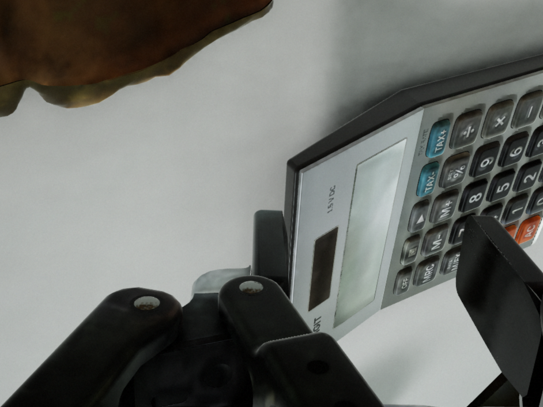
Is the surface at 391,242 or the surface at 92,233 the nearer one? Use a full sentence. Between the surface at 391,242 and the surface at 92,233, the one more in the foreground is the surface at 92,233.
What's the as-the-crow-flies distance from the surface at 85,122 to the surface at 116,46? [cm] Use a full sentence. A straight line from the surface at 85,122 to the surface at 116,46 would be 6.7 centimetres long.
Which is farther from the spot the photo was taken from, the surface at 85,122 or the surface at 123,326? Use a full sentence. Comparing the surface at 85,122 with the surface at 123,326, the object at greater depth is the surface at 85,122.
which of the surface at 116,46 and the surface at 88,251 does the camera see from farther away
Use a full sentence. Given the surface at 116,46 and the surface at 88,251, the farther one from the lens is the surface at 88,251.
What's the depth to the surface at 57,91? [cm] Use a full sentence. The surface at 57,91 sits 11.6 centimetres from the camera.
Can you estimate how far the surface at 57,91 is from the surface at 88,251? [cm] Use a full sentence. distance from the surface at 88,251 to the surface at 57,91 is roughly 10.3 centimetres
